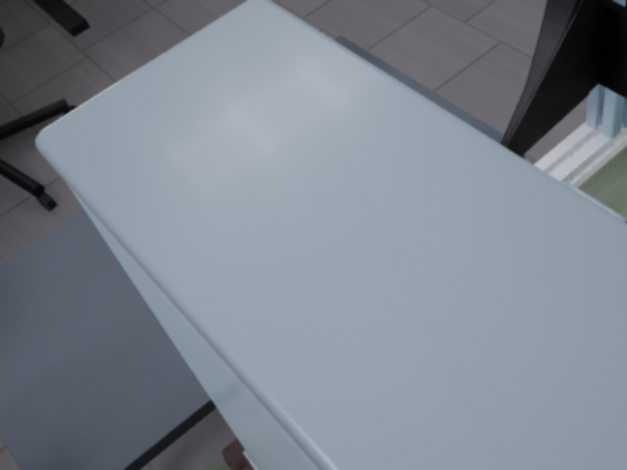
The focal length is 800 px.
Input: For point (x=331, y=393) and point (x=204, y=216), which is farther from the camera? Tell me briefly.
Output: Point (x=204, y=216).
Input: For point (x=247, y=468) and point (x=105, y=251), which is farther from the camera? Tell me briefly.
Output: Point (x=105, y=251).
Input: For point (x=348, y=310) and point (x=25, y=374), which is farther from the camera? Tell me briefly.
Output: Point (x=25, y=374).
Input: Find the distance between point (x=363, y=68) and the camera. Use inches. Roughly is fine. Tell me briefly.
Output: 15 in.
